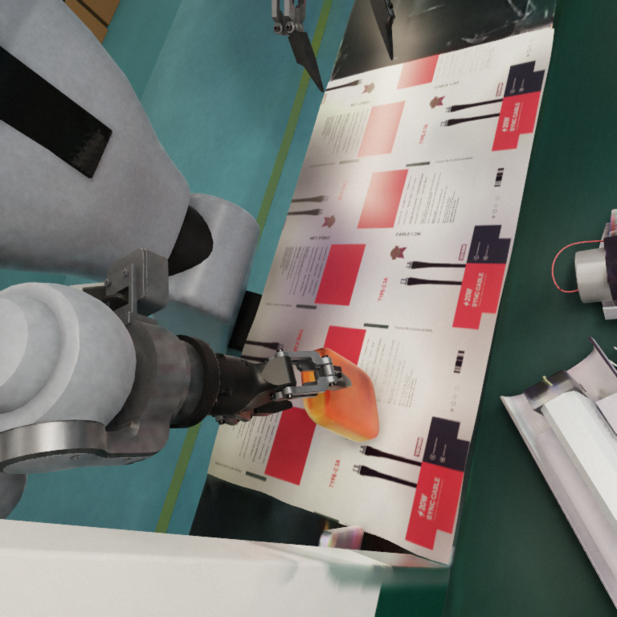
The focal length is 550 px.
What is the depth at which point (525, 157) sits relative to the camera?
65.0 cm

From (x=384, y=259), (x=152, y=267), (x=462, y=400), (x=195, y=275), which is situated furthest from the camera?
(x=195, y=275)

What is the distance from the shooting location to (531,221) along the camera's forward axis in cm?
61.8

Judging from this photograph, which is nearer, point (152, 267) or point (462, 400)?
point (152, 267)

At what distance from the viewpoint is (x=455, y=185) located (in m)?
0.69

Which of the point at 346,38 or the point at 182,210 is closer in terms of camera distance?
the point at 182,210

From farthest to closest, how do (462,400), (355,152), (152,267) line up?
(355,152) → (462,400) → (152,267)

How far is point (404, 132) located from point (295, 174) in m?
1.30

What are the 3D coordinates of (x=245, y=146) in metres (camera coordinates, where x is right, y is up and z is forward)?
(-0.262, 0.674, 2.285)

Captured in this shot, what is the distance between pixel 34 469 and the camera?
292 millimetres

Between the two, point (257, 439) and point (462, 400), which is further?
point (257, 439)

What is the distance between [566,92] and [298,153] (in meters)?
1.50

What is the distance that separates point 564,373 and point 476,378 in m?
0.11

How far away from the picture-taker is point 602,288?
1.629 ft

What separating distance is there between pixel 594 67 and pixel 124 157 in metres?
0.56

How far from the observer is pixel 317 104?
6.957 ft

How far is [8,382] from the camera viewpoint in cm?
27.0

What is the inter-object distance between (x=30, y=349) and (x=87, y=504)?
1971 mm

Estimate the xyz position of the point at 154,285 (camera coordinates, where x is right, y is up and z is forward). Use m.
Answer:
(-0.109, 0.016, 0.390)

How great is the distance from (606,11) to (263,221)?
1.47 metres

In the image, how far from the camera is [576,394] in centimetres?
47.6

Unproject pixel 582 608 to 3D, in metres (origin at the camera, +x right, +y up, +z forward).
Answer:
(0.230, -0.251, 0.460)

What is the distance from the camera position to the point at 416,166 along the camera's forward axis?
2.422 feet
